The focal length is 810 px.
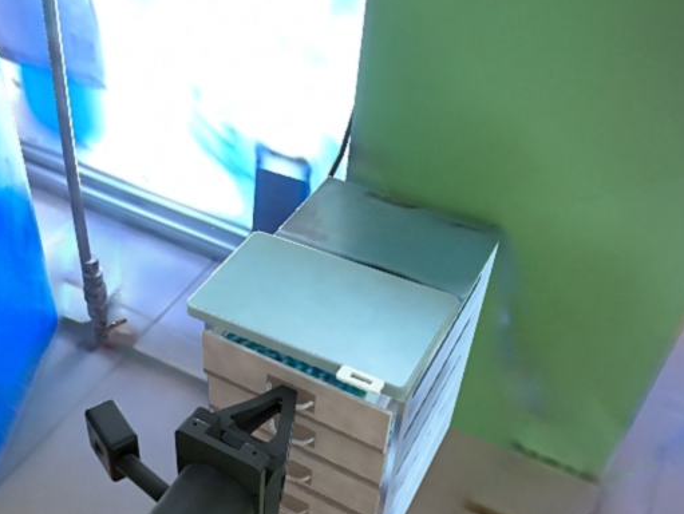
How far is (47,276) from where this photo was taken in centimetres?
90.5

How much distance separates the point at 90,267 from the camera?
88.0 cm

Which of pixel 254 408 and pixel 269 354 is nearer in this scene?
pixel 254 408

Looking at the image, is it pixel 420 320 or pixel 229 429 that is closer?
pixel 229 429

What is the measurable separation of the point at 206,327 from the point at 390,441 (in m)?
0.168

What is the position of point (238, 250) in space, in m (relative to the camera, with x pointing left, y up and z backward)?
(0.085, 0.005, -0.663)

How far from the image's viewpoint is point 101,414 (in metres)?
0.557

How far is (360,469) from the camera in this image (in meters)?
0.641

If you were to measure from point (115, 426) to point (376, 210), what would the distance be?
12.16 inches

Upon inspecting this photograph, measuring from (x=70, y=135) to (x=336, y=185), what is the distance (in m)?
0.262

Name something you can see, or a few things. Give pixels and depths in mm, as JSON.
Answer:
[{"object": "metal pipe", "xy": [91, 279], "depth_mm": 888}]

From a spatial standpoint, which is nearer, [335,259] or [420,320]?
[420,320]

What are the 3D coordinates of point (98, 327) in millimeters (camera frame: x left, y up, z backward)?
(286, -83, -940)

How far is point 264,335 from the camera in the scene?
0.594 m

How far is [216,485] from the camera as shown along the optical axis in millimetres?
516

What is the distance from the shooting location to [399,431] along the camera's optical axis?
602 mm

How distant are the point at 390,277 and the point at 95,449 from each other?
0.259 metres

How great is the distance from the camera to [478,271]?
686mm
